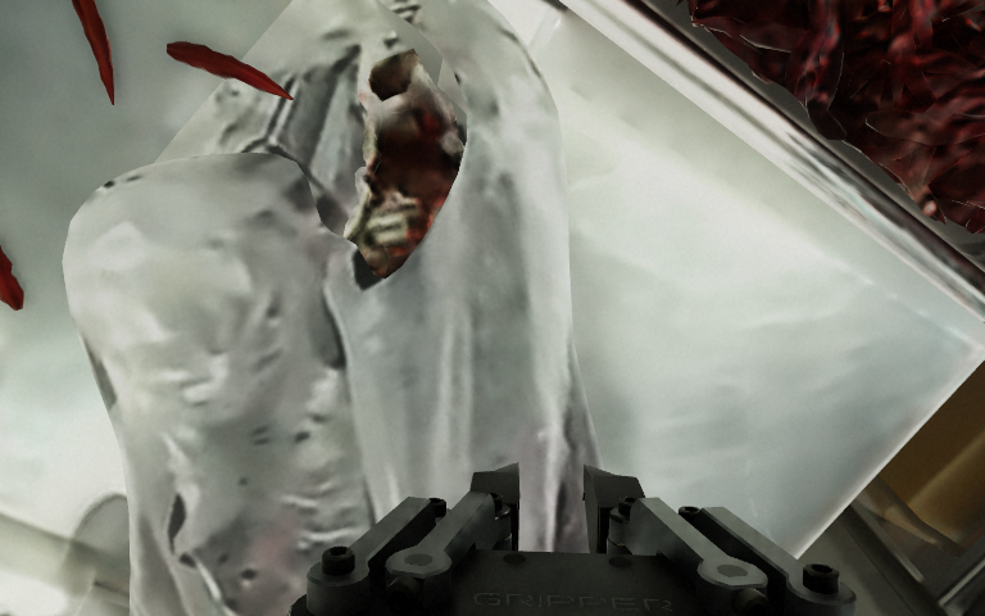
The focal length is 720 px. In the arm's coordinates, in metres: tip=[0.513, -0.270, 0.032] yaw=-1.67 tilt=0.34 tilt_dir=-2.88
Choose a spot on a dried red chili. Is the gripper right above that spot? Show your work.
Dried red chili: pixel (92, 35)
Where the gripper would land: (519, 351)
Offset right in the image ≈ -0.192 m
Offset up in the image ≈ 0.126 m
Image right, in the arm's axes = (cos(yaw), sin(yaw)) = (cos(-1.67), sin(-1.67)) = (-0.099, -0.995)
Image up, in the arm's axes = (-sin(yaw), cos(yaw)) = (0.995, -0.099)
Move = offset right * image right + offset up * image up = -0.192 * (-0.099, -0.995) + 0.126 * (0.995, -0.099) = (0.144, 0.179) m
Goal = tip + move = (0.513, -0.270) + (0.144, 0.179) = (0.657, -0.091) m
Length of the move = sqrt(0.144^2 + 0.179^2) = 0.230 m
Lined up (within 0.02 m)? 0.230 >= 0.02, so no
